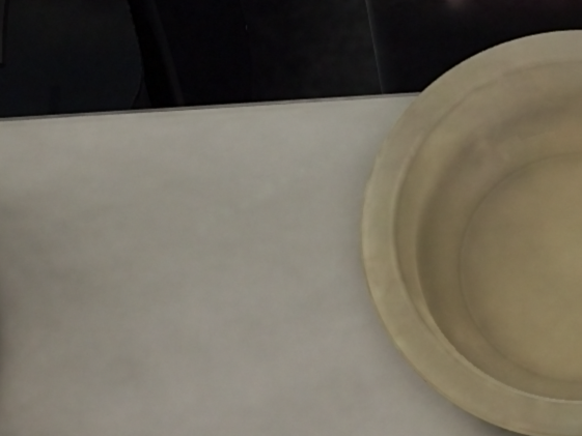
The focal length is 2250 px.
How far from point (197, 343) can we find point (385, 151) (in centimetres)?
10.1

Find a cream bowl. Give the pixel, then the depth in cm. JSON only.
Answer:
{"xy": [547, 279], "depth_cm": 83.6}

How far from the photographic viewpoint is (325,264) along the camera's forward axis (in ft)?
2.79

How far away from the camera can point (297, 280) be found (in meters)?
0.85

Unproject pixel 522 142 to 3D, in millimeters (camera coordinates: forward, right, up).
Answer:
(853, 88, 29)

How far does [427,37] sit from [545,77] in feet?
1.84

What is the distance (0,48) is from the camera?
1.21 meters

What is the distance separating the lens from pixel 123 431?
32.75 inches

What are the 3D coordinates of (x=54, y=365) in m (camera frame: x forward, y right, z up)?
(0.845, -0.088, -0.055)

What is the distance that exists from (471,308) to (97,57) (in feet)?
1.62

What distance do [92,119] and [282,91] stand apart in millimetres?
829

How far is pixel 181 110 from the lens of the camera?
882 millimetres

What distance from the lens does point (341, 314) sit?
84.0cm

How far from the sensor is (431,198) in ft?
2.75

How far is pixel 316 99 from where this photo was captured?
34.55 inches
